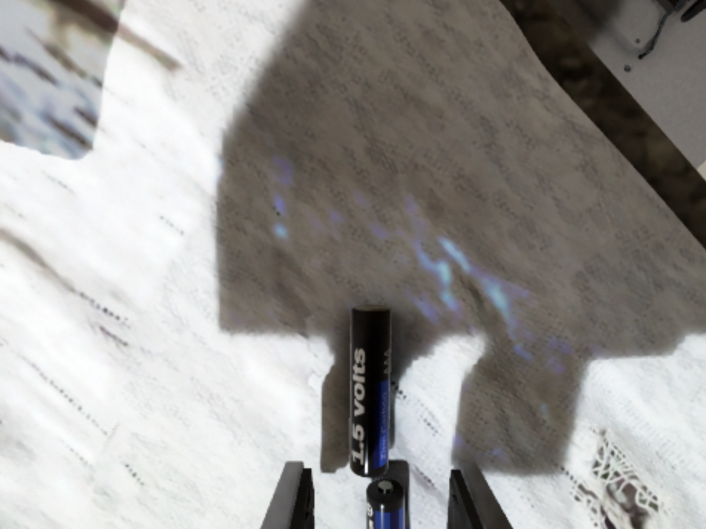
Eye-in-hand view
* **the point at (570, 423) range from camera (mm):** 98
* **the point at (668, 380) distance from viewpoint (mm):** 98
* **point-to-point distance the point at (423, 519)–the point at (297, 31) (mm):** 134
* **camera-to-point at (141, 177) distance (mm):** 99
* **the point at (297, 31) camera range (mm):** 96
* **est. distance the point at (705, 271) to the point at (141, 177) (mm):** 151
